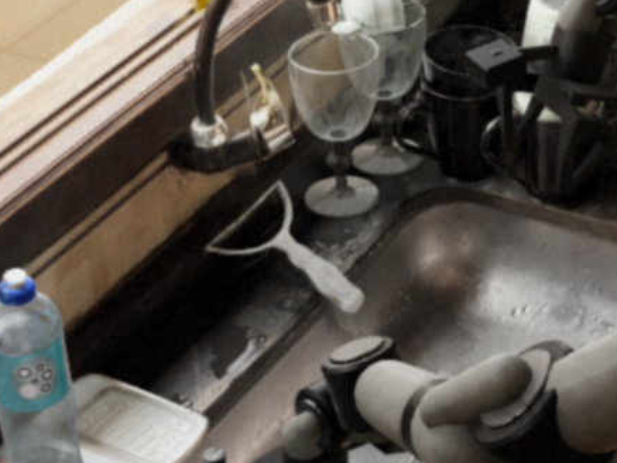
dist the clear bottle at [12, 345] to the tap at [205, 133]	0.4 m.
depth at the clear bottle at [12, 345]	1.5 m.
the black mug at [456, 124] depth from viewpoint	2.0 m.
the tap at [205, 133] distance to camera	1.8 m.
